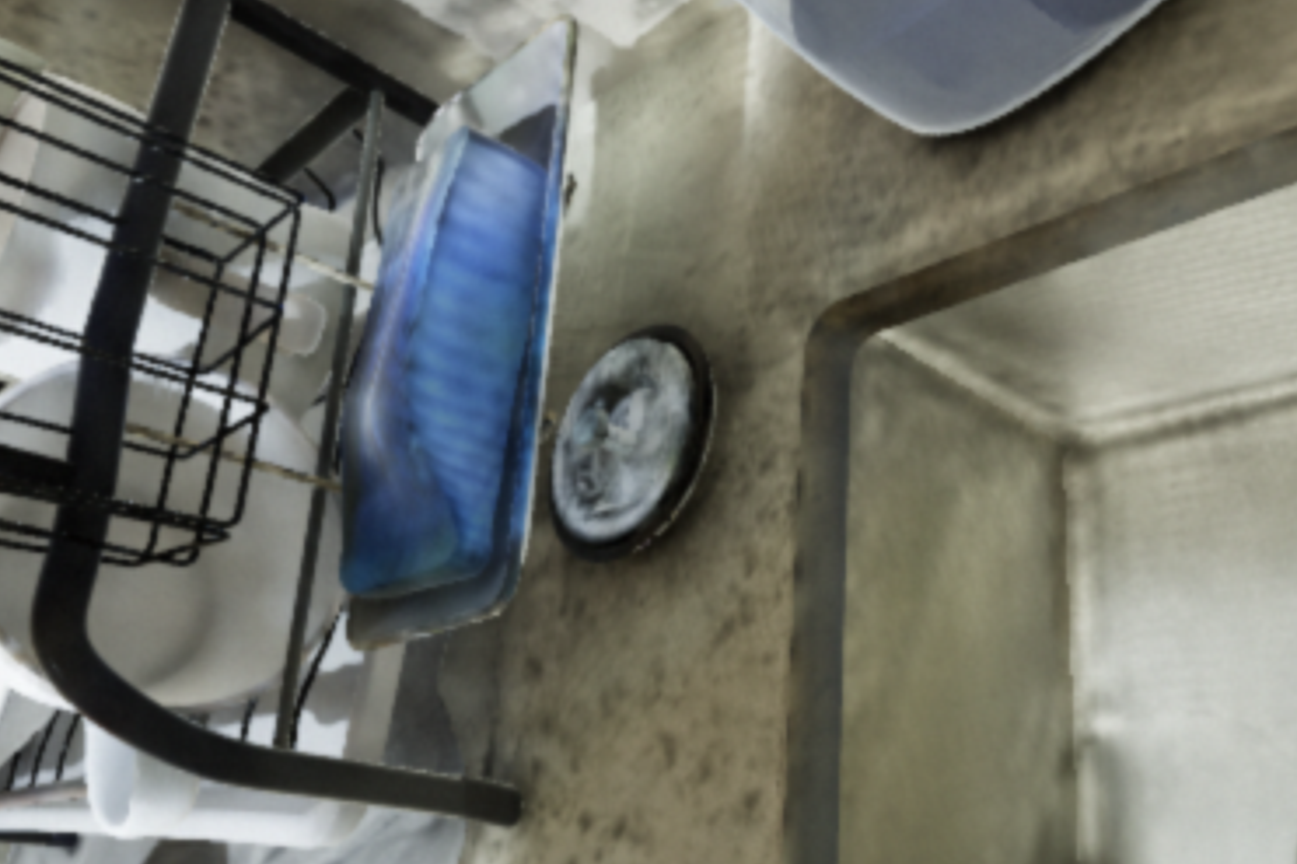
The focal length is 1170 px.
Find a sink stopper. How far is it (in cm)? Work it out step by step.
Location: (599, 512)
Opposite edges: (585, 558), (679, 325)
Apparent size = √((679 - 585)² + (558 - 325)²) = 251 px
Physical size ≈ 8.1 cm
Distance from the camera = focal length · physical size / apparent size = 1170 · 8.1 / 251 = 37.8 cm
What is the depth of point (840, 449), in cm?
35.1
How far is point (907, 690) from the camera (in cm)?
35.9
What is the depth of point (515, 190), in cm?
32.8
